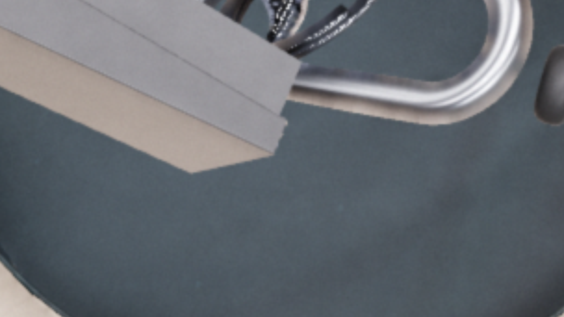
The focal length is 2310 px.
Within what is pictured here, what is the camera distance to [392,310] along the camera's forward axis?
459 mm

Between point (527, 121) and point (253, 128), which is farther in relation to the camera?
point (527, 121)

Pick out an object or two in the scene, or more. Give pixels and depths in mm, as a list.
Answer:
- silver snap hook (503, 36): 276 mm

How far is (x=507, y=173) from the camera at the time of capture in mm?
465

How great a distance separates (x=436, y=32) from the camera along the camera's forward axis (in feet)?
1.552

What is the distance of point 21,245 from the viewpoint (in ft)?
1.531

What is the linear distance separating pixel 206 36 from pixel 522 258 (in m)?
0.202

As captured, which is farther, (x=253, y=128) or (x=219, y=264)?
(x=219, y=264)

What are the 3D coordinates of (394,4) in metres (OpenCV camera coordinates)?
(0.023, -0.032, 0.475)

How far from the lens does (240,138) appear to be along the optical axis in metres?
0.269

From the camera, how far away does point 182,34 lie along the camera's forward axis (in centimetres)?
26.8

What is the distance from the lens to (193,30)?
0.269 meters

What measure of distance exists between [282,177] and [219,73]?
0.198 metres

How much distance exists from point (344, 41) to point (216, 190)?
4.1 cm

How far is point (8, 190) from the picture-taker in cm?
47.0

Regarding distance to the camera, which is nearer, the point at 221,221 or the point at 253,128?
the point at 253,128

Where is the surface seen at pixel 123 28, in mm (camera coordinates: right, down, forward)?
(-18, -15, 264)

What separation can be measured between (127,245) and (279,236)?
31 mm
